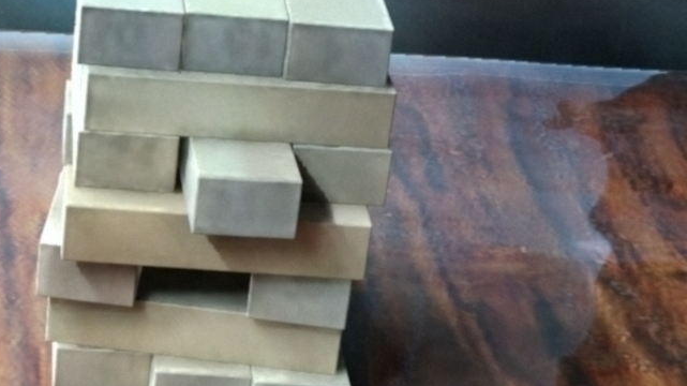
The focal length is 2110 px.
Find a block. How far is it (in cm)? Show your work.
Pixel: (123, 94)
Edges: (81, 102), (394, 111)
Span in the image = sqrt((394 - 81)^2 + (111 - 102)^2) = 313 px
True span: about 7.5 cm
Distance = focal length * true span / span in the image = 2110 * 7.5 / 313 = 50.6 cm
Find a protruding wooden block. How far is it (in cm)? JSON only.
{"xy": [215, 189], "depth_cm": 49.0}
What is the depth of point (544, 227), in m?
0.66
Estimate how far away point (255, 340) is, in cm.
53.2
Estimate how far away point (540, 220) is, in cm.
66.8
